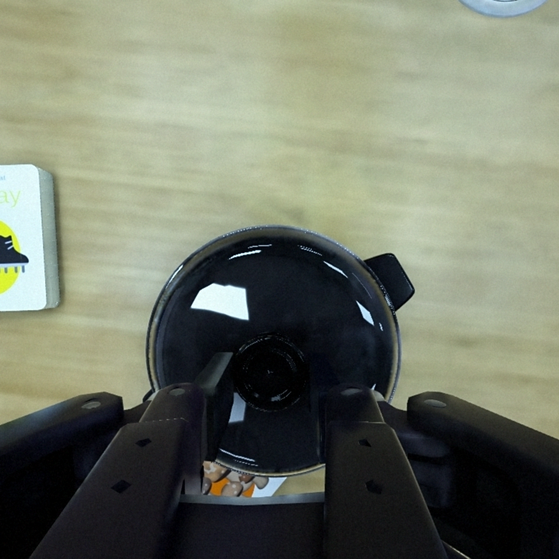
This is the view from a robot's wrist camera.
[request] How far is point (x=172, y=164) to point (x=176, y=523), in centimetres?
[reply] 21.5 cm
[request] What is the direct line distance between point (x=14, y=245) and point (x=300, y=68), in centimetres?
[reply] 23.5 cm
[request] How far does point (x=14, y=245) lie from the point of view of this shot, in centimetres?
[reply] 19.8 cm
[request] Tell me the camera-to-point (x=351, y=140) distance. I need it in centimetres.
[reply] 20.7 cm
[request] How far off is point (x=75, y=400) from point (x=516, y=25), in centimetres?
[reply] 32.9 cm
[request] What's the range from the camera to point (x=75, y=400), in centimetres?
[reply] 6.9 cm
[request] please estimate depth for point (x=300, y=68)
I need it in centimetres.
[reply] 20.5 cm
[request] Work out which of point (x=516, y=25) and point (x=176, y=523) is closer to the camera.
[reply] point (x=176, y=523)
